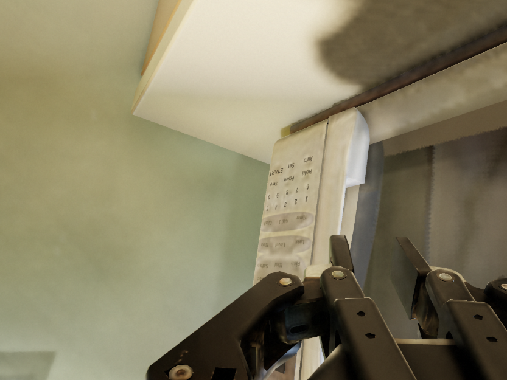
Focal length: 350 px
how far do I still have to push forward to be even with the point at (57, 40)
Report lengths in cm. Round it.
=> 28
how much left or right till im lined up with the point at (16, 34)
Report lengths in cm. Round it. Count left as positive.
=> +34
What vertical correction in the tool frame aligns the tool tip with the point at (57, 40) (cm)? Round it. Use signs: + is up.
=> +13
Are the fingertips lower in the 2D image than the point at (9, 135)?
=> yes
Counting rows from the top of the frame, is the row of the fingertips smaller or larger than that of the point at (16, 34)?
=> larger
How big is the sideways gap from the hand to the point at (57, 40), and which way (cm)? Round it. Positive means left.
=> +31
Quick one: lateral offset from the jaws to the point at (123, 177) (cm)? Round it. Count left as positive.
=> +25
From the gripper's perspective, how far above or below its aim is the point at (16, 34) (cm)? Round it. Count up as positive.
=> +13
